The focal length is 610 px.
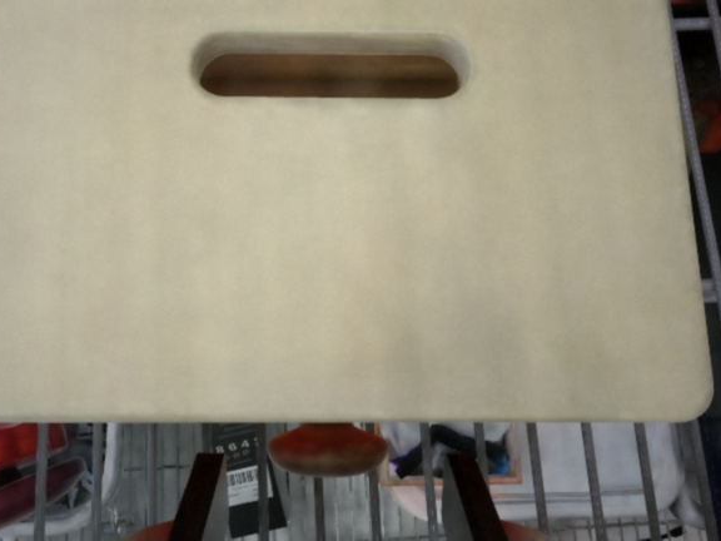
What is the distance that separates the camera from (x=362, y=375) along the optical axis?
0.12 m

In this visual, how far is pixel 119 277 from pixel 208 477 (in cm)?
5.8

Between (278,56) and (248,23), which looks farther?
(278,56)

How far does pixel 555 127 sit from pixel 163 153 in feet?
0.27

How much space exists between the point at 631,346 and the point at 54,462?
2.371 ft

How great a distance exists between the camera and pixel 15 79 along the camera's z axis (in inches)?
4.91

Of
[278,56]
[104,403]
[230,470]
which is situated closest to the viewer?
[104,403]

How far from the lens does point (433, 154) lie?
128mm

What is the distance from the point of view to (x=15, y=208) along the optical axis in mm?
119

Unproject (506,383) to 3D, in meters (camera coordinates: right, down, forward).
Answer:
(0.028, 0.022, 0.120)

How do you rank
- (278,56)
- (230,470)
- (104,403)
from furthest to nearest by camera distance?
1. (230,470)
2. (278,56)
3. (104,403)

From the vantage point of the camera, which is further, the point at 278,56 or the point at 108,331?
the point at 278,56

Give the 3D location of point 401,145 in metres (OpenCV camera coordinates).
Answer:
(0.008, -0.026, 0.128)

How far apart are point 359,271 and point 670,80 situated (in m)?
0.08

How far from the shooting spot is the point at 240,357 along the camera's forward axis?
0.12 metres

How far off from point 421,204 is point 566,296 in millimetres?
34

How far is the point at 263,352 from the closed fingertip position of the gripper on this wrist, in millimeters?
66

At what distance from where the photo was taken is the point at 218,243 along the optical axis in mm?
121

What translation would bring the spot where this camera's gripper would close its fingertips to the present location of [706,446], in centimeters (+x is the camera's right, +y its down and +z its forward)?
(33.7, 11.2, 43.5)

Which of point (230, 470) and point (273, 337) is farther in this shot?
point (230, 470)

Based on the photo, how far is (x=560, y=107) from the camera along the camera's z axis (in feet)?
0.43

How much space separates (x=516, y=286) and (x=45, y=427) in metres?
0.18

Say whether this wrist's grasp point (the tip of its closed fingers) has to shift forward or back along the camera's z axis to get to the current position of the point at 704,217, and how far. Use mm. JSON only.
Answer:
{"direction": "forward", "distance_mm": 83}

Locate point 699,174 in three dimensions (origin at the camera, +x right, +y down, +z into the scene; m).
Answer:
(0.136, -0.039, 0.254)

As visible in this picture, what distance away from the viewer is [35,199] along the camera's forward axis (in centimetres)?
12.0

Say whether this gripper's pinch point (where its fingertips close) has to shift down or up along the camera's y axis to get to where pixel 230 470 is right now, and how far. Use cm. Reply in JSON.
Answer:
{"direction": "down", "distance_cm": 16.4}

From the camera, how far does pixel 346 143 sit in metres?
0.13
